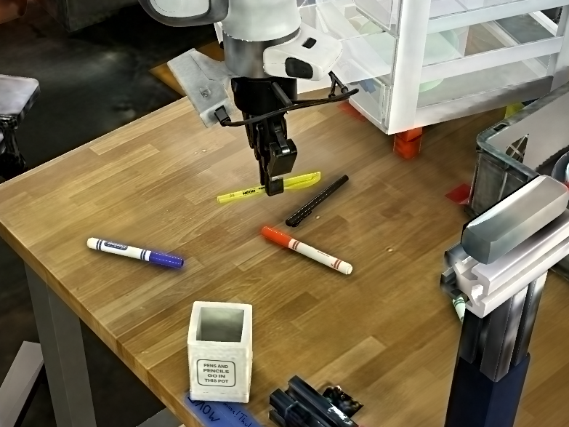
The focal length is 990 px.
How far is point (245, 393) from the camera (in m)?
1.13
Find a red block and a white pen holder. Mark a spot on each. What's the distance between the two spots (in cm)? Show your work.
Red block: at (408, 142), depth ≈ 146.1 cm
White pen holder: at (211, 335), depth ≈ 116.2 cm
Offset in the image plane ≈ 38.2 cm
Depth offset = 146.1 − 116.2 = 29.9 cm
Distance = √(offset in the image plane² + depth offset²) = √(38.2² + 29.9²) = 48.5 cm
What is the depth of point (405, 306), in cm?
125.1
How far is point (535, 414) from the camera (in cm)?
111.7
